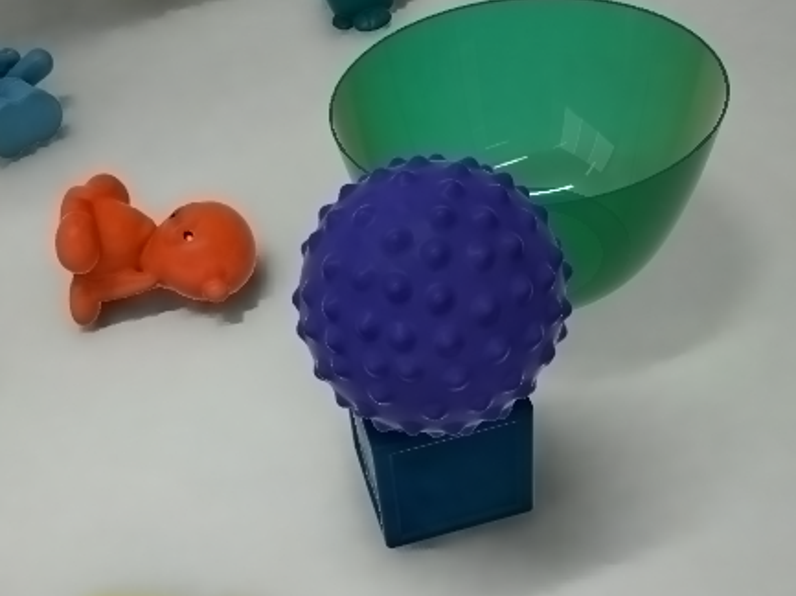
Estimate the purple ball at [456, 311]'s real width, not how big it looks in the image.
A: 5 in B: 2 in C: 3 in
C
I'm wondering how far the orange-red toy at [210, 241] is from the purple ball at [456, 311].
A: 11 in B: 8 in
B
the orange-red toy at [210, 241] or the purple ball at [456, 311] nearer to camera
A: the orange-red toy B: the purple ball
B
